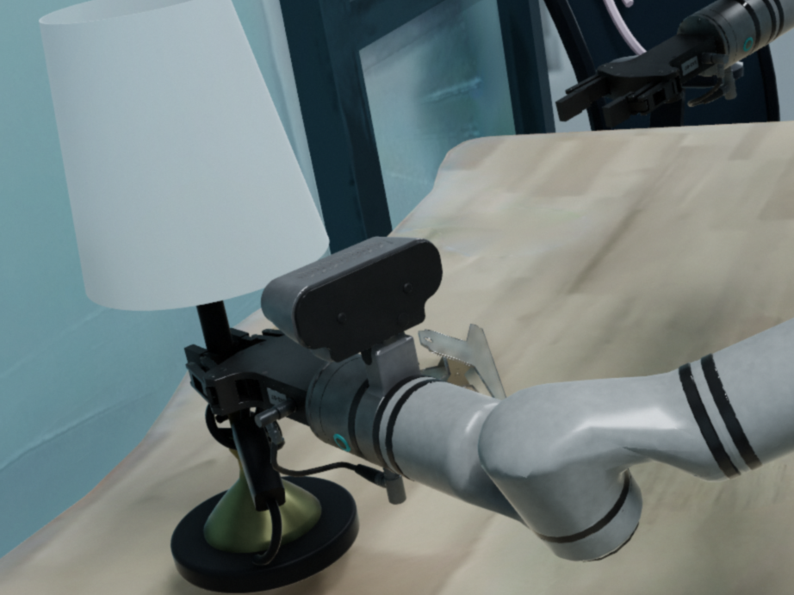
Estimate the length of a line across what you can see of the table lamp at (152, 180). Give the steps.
Actual span ≈ 13.8 cm
Edges: (68, 195), (295, 156)
Apparent span = √((295 − 68)² + (195 − 156)²) = 230 px
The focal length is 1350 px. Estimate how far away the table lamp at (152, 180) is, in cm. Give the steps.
Distance from the camera = focal length × actual span / apparent span = 1350 × 13.8 / 230 = 81.0 cm
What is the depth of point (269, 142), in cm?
81.4
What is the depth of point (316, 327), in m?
0.691
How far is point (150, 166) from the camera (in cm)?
77.8
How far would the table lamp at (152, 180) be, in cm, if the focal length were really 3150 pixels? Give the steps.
Distance from the camera = focal length × actual span / apparent span = 3150 × 13.8 / 230 = 189.0 cm
